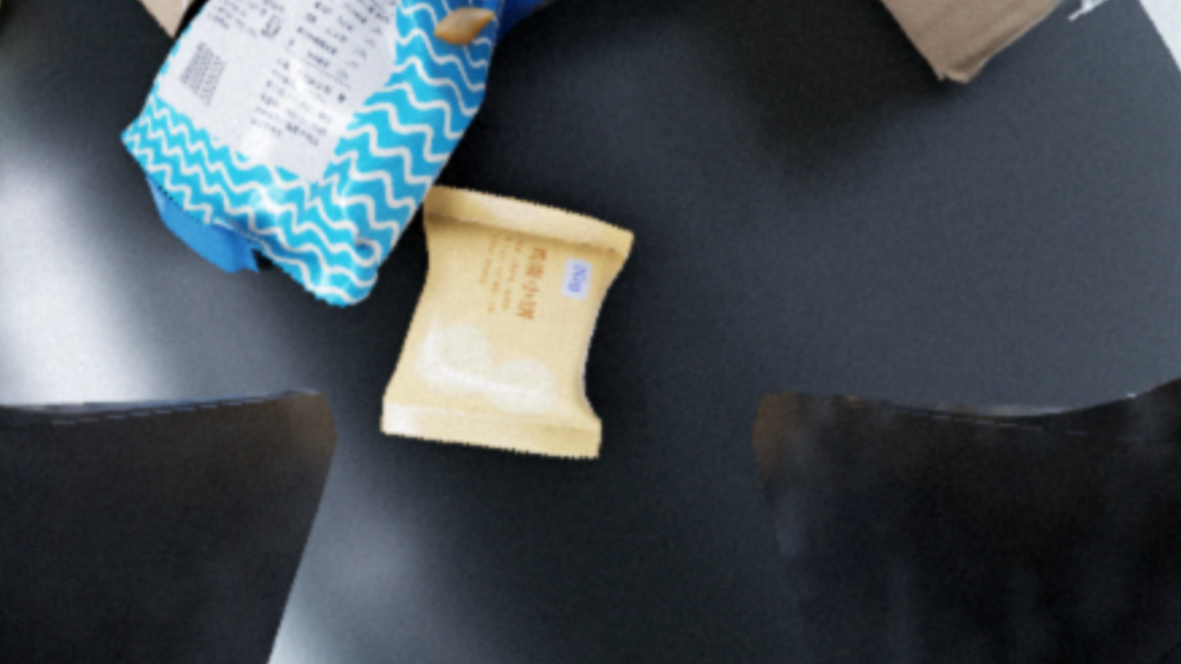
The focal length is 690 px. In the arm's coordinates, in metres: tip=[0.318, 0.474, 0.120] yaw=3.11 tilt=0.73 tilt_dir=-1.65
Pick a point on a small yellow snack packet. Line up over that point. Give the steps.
Small yellow snack packet: pixel (467, 360)
Where the gripper would land: (534, 391)
Error right in the image ≈ -0.019 m
Error up in the image ≈ 0.008 m
Image right, in the arm's axes = (cos(yaw), sin(yaw)) = (cos(3.11), sin(3.11)) = (-1.000, 0.032)
Image up, in the arm's axes = (-sin(yaw), cos(yaw)) = (-0.032, -1.000)
Move = error right · image right + error up · image up = -0.019 · (-1.000, 0.032) + 0.008 · (-0.032, -1.000) = (0.019, -0.009) m
New position = tip + move = (0.318, 0.474) + (0.019, -0.009) = (0.337, 0.465) m
Distance to move = √(0.019² + (-0.009)²) = 0.021 m
Already lined up (within 0.02 m)? 0.021 ≥ 0.02, so no
